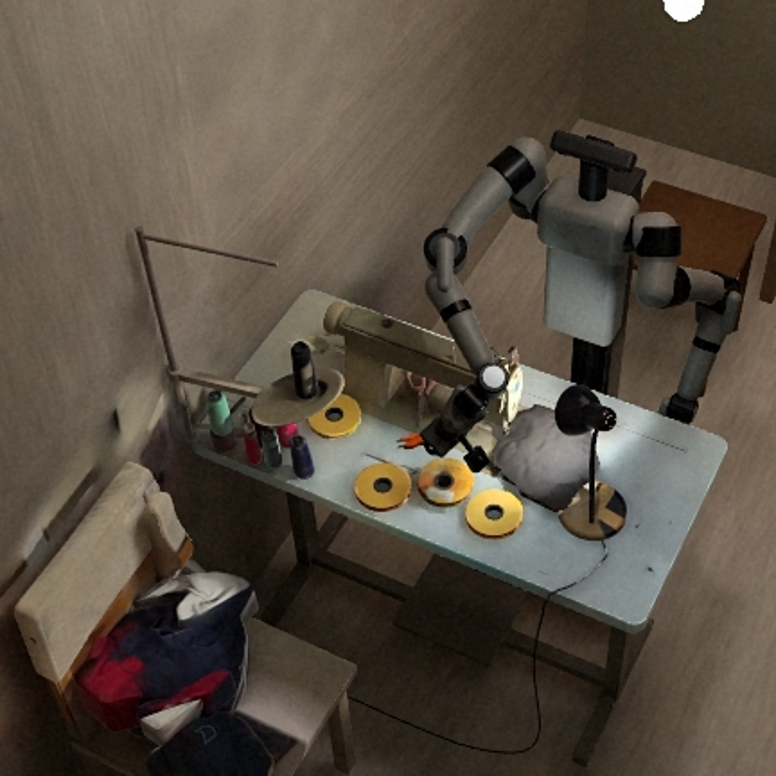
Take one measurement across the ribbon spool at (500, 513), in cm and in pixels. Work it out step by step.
True size ≈ 12.1 cm
Edges: (465, 513), (522, 513)
Size in pixels = 522 - 465 = 57 px
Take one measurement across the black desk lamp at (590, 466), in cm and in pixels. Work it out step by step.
True size ≈ 31.7 cm
Edges: (589, 389), (592, 540)
Size in pixels = √((592 - 589)² + (540 - 389)²) = 151 px
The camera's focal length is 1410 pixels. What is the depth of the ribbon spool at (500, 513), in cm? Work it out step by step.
Depth = focal length × true size / size in pixels = 1410 × 12.1 / 57 = 299.3 cm
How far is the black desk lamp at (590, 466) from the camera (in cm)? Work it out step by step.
Depth = focal length × true size / size in pixels = 1410 × 31.7 / 151 = 296.0 cm
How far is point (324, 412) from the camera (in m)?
3.20
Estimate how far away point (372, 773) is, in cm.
349.0
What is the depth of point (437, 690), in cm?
363.7
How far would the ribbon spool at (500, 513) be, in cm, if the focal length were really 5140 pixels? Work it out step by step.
Depth = focal length × true size / size in pixels = 5140 × 12.1 / 57 = 1091.1 cm
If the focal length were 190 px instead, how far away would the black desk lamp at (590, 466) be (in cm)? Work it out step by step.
Depth = focal length × true size / size in pixels = 190 × 31.7 / 151 = 39.9 cm
